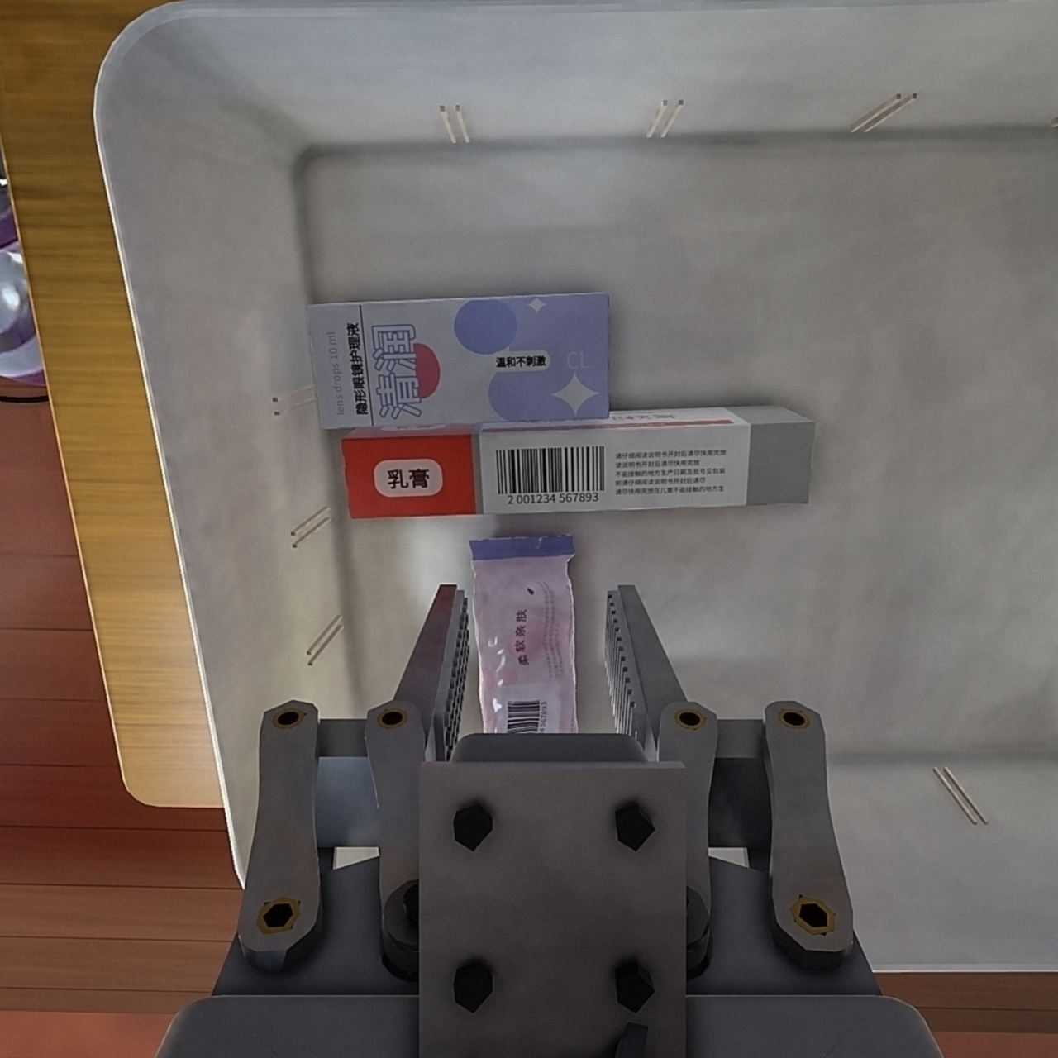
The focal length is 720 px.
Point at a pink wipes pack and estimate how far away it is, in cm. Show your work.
Pixel: (543, 627)
Endpoints: (476, 638), (573, 633)
Size in pixels = sqrt((573 - 476)^2 + (638 - 633)^2) = 97 px
Actual size ≈ 3.2 cm
Depth = focal length * actual size / size in pixels = 720 * 3.2 / 97 = 23.8 cm
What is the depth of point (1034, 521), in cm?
25.4
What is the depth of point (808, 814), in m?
0.117
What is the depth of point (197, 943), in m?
1.153
